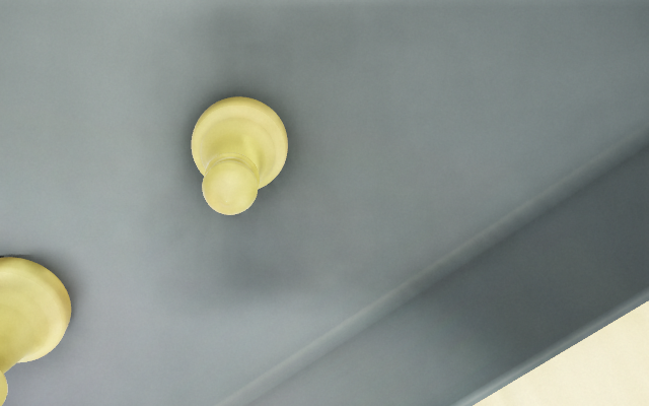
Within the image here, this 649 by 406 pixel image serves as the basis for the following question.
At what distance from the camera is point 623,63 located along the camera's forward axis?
6.63 inches

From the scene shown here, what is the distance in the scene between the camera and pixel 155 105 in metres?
0.170

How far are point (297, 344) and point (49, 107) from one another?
0.276 feet

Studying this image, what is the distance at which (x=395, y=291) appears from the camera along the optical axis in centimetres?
19.1

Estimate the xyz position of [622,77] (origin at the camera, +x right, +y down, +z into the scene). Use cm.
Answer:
(6.6, -2.8, 17.0)

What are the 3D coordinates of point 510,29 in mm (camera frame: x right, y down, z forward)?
(40, -37, 165)

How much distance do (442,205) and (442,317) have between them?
27 millimetres

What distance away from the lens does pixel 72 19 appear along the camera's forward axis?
16.2 centimetres

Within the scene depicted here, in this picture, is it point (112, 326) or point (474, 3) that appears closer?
point (474, 3)

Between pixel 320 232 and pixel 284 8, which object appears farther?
pixel 320 232

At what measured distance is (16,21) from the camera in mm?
162

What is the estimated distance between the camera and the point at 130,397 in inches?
7.98

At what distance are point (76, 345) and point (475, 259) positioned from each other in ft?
0.339

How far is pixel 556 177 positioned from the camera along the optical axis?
0.179 meters

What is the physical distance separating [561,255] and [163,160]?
0.308 feet

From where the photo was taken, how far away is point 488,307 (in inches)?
7.01
